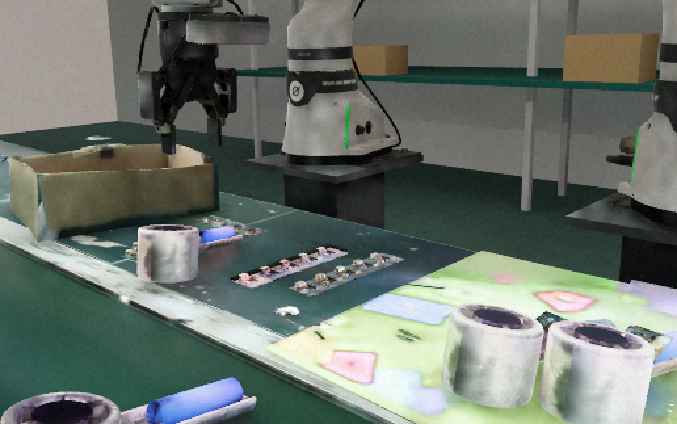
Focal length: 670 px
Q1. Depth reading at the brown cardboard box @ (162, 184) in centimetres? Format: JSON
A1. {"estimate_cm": 88.4}

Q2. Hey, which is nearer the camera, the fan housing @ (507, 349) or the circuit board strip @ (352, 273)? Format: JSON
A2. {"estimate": "fan housing"}

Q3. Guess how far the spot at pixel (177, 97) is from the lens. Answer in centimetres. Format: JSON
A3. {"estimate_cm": 81.5}

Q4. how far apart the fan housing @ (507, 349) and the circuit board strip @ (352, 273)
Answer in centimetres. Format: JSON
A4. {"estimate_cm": 28.4}

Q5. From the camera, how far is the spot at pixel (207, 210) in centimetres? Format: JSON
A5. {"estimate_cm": 93.6}

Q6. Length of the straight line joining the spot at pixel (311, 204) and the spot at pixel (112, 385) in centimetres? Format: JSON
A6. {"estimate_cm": 73.5}

